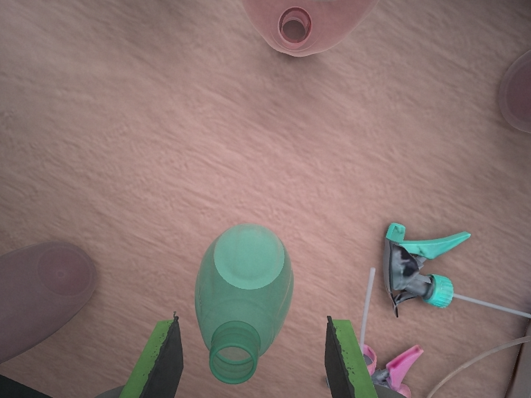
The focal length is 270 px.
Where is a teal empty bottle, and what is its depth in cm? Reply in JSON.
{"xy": [236, 307], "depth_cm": 15.8}
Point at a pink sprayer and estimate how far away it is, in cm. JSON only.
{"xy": [383, 378], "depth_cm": 28.6}
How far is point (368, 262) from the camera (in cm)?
28.0
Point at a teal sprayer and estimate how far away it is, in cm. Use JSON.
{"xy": [402, 272], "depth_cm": 26.0}
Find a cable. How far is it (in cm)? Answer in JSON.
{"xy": [429, 396], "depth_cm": 30.0}
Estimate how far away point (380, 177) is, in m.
0.262
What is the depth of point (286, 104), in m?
0.248
